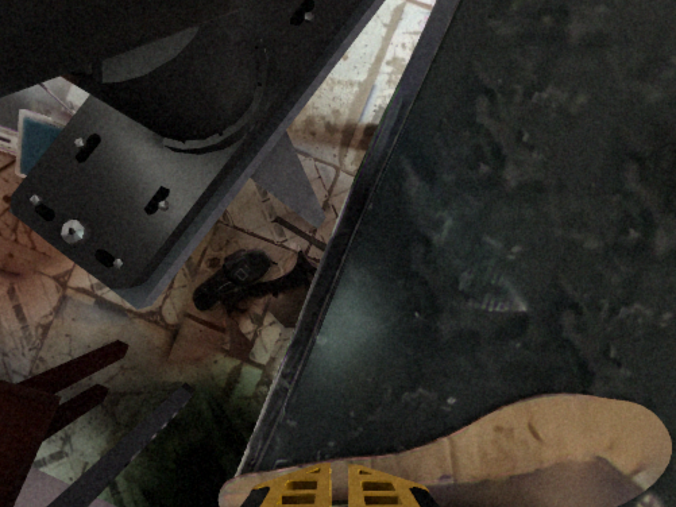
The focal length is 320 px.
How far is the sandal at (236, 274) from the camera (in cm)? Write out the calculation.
Physical span ≈ 25.3 cm
Endpoints: (194, 300), (268, 256)
Span in the image = √((268 - 194)² + (300 - 256)²) = 86 px
Depth = focal length · physical span / span in the image = 320 · 25.3 / 86 = 94.1 cm
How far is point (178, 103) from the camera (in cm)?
10.8
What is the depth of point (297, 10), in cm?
15.0
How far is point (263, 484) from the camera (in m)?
0.107
